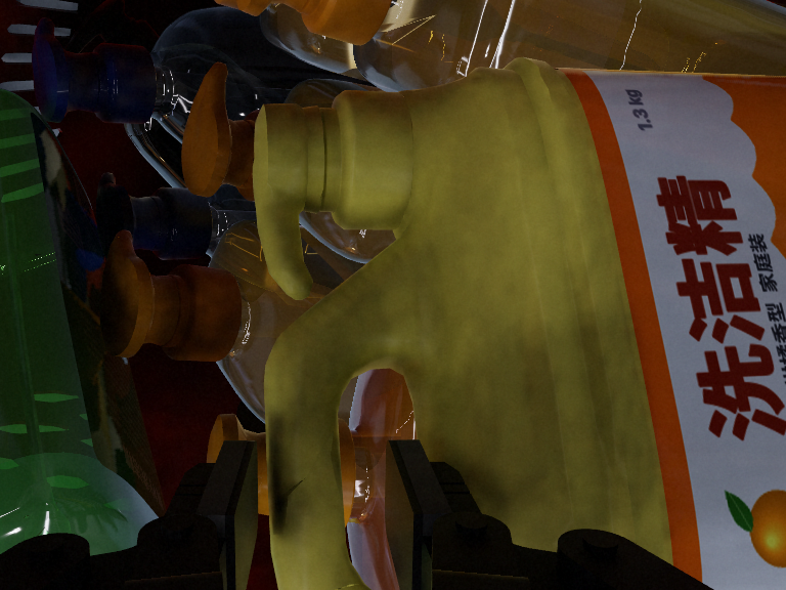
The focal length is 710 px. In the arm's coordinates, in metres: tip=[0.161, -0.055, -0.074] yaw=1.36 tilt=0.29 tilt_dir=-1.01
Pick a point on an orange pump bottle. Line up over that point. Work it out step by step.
Orange pump bottle: at (214, 143)
Spot straight below the gripper: (335, 453)
Gap right in the image: about -0.064 m
Gap up in the image: about 0.052 m
Image right, in the arm's axes = (cos(yaw), sin(yaw)) = (cos(1.36), sin(1.36)) = (0.209, 0.978)
Image up, in the arm's axes = (-sin(yaw), cos(yaw)) = (-0.978, 0.209)
Move = gap right * image right + gap up * image up = -0.064 * (0.209, 0.978) + 0.052 * (-0.978, 0.209) = (-0.064, -0.052) m
New position = tip + move = (0.161, -0.055) + (-0.064, -0.052) = (0.097, -0.107) m
Distance to move = sqrt((-0.064)^2 + (-0.052)^2) = 0.082 m
Lined up to begin with (within 0.02 m)? 0.082 >= 0.02, so no
